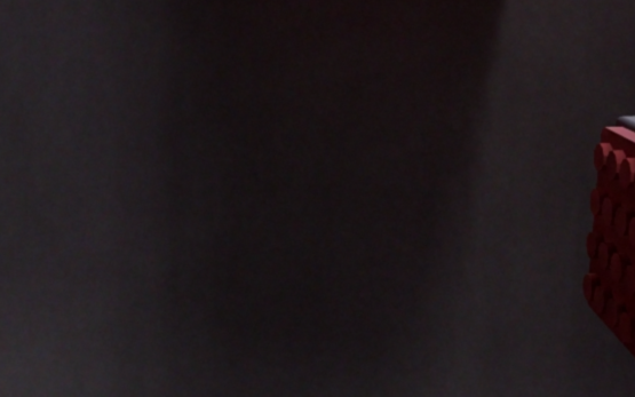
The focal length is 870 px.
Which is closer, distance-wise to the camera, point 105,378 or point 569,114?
point 569,114

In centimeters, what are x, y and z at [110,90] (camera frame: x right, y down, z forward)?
(-8.5, -4.4, 35.7)

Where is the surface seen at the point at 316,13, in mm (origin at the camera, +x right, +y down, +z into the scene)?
(-1, -73, 345)

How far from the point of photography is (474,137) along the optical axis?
0.343 meters

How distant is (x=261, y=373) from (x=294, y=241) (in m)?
0.057

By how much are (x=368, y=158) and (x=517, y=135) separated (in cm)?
5.8

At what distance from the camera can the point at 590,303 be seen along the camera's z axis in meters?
0.103

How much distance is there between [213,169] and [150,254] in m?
0.045

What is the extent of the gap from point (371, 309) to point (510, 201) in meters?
0.070

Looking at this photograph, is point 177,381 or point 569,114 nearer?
point 569,114

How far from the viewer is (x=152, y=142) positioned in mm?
357

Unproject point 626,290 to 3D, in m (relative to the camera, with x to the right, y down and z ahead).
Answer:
(0.032, 0.009, 0.090)

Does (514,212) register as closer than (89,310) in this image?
Yes

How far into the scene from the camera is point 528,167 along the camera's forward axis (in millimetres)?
341

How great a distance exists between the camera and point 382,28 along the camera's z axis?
343mm

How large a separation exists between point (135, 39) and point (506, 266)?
0.175 m

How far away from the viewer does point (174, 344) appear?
364 millimetres

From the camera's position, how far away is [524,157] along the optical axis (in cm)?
34.1

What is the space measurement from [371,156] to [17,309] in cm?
16.5

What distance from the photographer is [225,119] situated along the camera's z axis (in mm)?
353

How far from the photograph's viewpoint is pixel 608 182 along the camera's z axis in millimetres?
98
